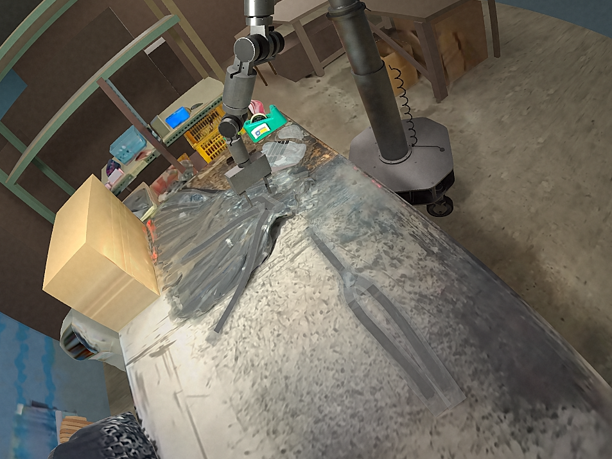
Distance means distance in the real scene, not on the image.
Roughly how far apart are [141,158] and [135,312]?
0.751 m

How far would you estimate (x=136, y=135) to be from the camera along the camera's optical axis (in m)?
1.417

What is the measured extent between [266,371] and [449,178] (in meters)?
1.336

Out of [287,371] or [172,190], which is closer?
[287,371]

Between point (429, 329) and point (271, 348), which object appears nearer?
point (429, 329)

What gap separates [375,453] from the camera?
625 mm

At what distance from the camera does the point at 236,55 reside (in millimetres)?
761

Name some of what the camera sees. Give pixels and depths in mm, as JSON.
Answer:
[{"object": "green tape dispenser", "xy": [251, 126], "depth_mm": 1465}, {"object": "long grey strap", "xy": [264, 201], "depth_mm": 1187}, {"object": "translucent plastic bag", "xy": [280, 153], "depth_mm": 1348}, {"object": "grey forked strap", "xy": [430, 385], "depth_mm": 666}, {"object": "cardboard box", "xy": [101, 255], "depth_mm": 957}]

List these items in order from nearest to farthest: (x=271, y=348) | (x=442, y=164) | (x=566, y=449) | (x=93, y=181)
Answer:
(x=566, y=449), (x=271, y=348), (x=93, y=181), (x=442, y=164)

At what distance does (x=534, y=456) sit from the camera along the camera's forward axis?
454 mm

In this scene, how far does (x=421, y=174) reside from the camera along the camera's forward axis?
1520 mm

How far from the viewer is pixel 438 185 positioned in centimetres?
156.0

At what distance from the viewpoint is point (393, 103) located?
136.3 centimetres

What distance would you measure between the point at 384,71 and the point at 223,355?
1.291 meters

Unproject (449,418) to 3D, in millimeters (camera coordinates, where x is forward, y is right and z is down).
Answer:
(605, 341, 446)

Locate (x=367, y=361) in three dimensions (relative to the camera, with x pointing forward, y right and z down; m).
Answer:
(0.775, 0.163, 0.346)

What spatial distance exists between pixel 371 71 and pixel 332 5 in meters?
0.333

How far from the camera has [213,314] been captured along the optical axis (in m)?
1.062
